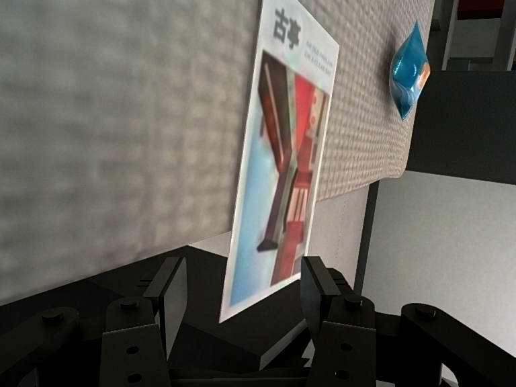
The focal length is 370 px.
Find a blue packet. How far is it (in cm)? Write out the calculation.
Position in the image: (402, 71)
Edges: (391, 62), (427, 79)
Apparent span = √((427 − 391)² + (79 − 62)²) = 40 px
True span ≈ 3.6 cm
Depth = focal length × true span / apparent span = 370 × 3.6 / 40 = 33.3 cm
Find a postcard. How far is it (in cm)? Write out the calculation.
Position in the image: (280, 193)
Edges: (263, 298), (303, 6)
Apparent span = √((303 − 263)² + (298 − 6)²) = 295 px
True span ≈ 14.3 cm
Depth = focal length × true span / apparent span = 370 × 14.3 / 295 = 17.9 cm
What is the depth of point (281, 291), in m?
0.313
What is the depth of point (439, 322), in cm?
9.6
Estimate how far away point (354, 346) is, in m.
0.077
